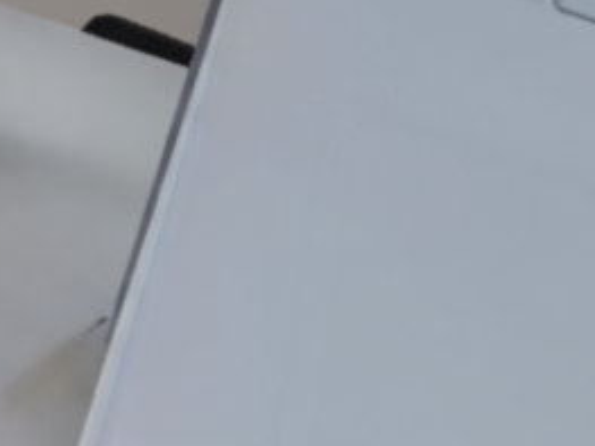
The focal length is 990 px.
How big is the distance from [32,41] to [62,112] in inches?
2.25

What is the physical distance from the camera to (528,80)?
26.3 cm

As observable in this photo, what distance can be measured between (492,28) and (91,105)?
335 millimetres

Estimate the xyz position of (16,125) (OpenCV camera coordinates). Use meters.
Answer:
(-0.153, -0.053, 0.535)

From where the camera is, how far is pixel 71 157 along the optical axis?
1.748ft

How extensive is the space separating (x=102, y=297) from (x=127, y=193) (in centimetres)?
6.8

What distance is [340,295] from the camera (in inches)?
7.81

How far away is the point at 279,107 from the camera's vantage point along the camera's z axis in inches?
8.94

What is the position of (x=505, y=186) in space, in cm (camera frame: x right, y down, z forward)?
(4.9, -0.9, 23.3)

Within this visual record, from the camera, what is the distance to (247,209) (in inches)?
8.09

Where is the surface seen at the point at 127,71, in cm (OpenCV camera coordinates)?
(-10.2, -9.1, 58.5)

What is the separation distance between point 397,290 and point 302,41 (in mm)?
74

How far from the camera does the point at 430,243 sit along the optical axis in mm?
214

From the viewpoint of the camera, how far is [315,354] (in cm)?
18.8

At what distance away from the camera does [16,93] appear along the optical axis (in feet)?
1.80

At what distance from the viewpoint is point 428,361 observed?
0.20m
